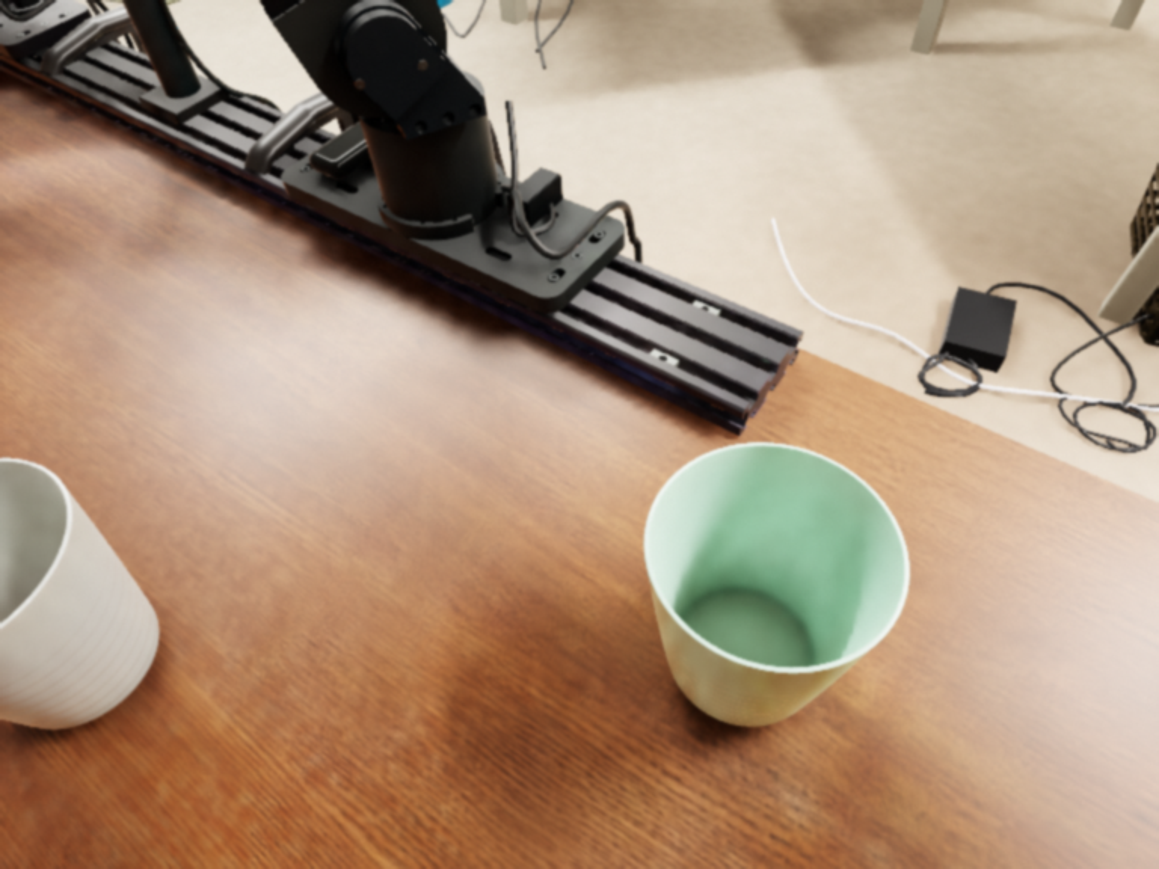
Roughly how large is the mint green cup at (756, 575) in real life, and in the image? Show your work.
Real span: about 8.2 cm
Edges: (665, 653), (866, 483)
Span in pixels = sqrt((866 - 665)^2 + (653 - 483)^2) = 263 px
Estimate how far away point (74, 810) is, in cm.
27.2
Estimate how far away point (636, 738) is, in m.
0.277
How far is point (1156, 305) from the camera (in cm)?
131.5
